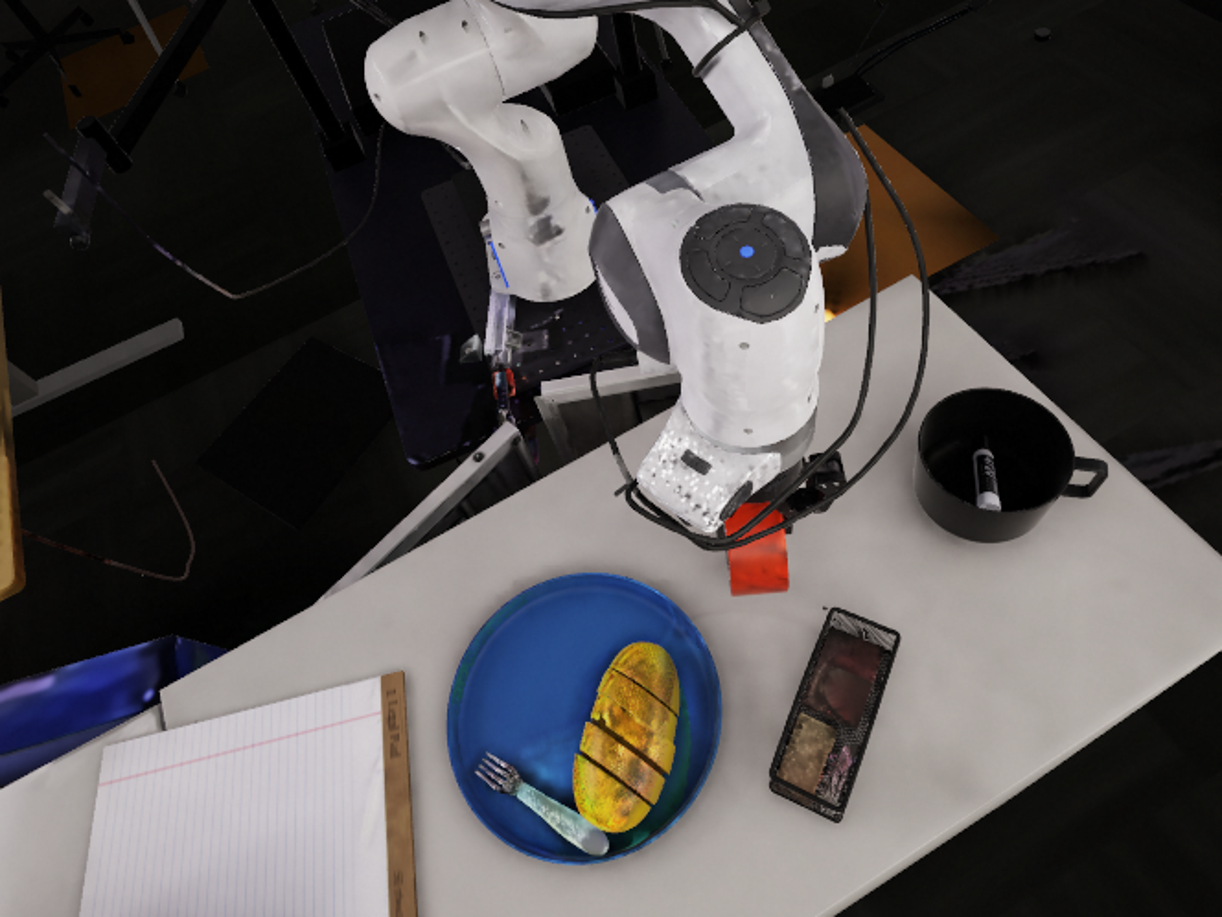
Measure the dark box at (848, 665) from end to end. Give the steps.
Actual span: about 7.5 cm
Opposite edges: (828, 718), (859, 637)
Span in the image = sqrt((859 - 828)^2 + (718 - 637)^2) = 87 px
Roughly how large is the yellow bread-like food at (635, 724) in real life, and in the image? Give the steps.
Actual span: about 15.3 cm
Opposite edges: (599, 828), (662, 648)
Span in the image = sqrt((662 - 599)^2 + (828 - 648)^2) = 191 px
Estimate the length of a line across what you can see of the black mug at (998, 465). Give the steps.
Actual span: about 14.0 cm
Opposite edges: (942, 528), (1049, 410)
Span in the image = sqrt((1049 - 942)^2 + (528 - 410)^2) = 159 px
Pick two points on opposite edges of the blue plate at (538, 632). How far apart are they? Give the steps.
Actual span: about 24.7 cm
Opposite edges: (584, 572), (584, 865)
Span in the image = 865 - 572 = 293 px
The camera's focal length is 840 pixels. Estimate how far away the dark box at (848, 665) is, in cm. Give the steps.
Distance = focal length * actual span / span in the image = 840 * 7.5 / 87 = 72.4 cm
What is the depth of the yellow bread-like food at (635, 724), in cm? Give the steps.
Distance = focal length * actual span / span in the image = 840 * 15.3 / 191 = 67.3 cm
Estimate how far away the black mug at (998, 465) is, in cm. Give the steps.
Distance = focal length * actual span / span in the image = 840 * 14.0 / 159 = 74.0 cm
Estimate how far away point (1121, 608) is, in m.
0.723
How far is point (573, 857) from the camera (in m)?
0.682
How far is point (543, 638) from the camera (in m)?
0.795
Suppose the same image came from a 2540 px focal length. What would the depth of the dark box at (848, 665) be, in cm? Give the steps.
Distance = focal length * actual span / span in the image = 2540 * 7.5 / 87 = 219.0 cm
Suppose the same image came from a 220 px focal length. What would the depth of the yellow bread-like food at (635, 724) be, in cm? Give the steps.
Distance = focal length * actual span / span in the image = 220 * 15.3 / 191 = 17.6 cm
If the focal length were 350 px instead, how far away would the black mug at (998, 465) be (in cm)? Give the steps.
Distance = focal length * actual span / span in the image = 350 * 14.0 / 159 = 30.8 cm
